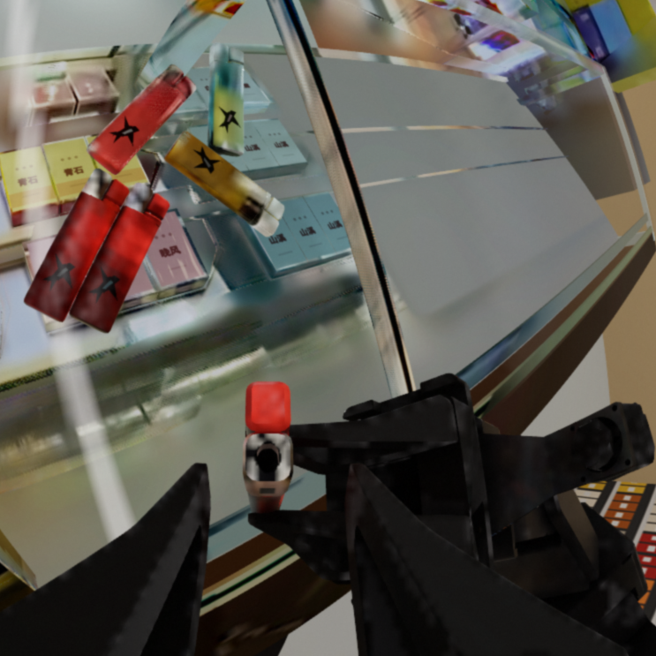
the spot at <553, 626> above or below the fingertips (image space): below
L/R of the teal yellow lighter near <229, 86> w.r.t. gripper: left
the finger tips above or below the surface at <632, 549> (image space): above
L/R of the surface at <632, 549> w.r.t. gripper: right
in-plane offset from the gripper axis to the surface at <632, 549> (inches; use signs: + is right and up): 12.0, -8.5
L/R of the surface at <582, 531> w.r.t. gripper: right
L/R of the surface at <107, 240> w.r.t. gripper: left
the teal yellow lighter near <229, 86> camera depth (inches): 10.9
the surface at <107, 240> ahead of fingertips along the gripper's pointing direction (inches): 5.5
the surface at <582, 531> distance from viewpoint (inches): 9.8
